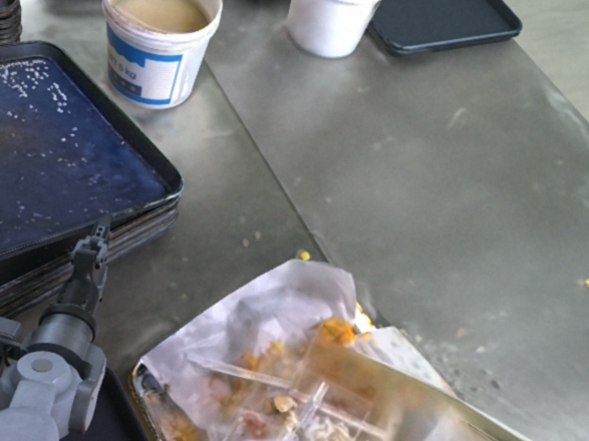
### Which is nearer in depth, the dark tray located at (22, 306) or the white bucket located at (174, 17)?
The dark tray

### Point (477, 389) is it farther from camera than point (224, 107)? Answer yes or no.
No

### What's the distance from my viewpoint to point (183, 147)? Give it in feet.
4.6 ft

